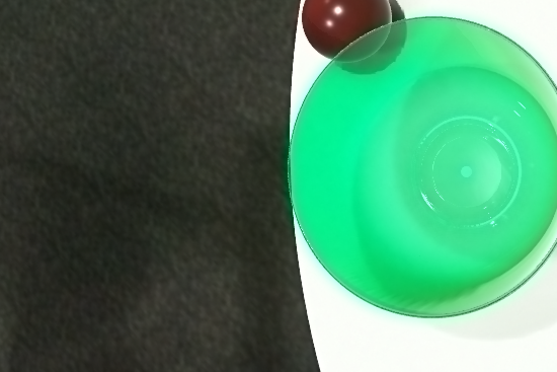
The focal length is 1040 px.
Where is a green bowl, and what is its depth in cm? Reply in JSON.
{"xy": [470, 165], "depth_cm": 59.9}
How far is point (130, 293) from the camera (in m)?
1.51
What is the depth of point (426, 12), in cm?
62.1
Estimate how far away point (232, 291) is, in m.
1.46
